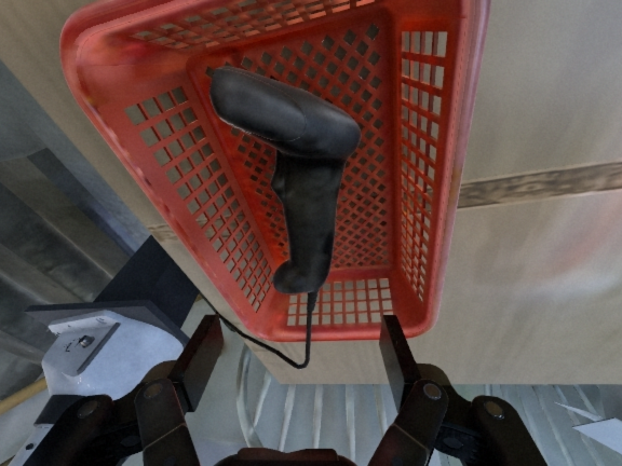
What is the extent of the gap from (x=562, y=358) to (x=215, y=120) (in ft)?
1.918

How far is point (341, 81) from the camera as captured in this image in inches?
6.89

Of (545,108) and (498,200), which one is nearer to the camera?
(545,108)

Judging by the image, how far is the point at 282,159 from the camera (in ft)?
0.543

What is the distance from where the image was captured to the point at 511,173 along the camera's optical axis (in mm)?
204

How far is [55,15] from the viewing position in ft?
0.554

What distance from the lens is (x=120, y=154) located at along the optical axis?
0.143 metres

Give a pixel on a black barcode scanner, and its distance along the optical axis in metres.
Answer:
(303, 167), 0.161 metres

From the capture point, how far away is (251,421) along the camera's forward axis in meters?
0.528

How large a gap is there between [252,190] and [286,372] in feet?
1.446

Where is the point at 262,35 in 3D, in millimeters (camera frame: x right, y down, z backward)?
(-29, -120, -155)

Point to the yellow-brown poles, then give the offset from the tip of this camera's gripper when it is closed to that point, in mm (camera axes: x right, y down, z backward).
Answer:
[27,395], offset (-1415, 770, -1177)

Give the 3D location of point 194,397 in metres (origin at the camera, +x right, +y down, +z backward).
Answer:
(-0.048, 0.069, -0.109)

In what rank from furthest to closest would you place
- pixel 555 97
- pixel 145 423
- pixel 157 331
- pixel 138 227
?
pixel 138 227 → pixel 157 331 → pixel 555 97 → pixel 145 423

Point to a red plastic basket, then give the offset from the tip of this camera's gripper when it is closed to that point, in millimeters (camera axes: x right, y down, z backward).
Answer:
[132, 71], offset (-92, -134, 7)

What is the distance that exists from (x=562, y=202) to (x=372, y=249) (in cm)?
17.0

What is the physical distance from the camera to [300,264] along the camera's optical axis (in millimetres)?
202

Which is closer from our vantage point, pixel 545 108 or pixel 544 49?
pixel 544 49

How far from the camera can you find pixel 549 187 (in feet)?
0.684

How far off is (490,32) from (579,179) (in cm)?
14.5
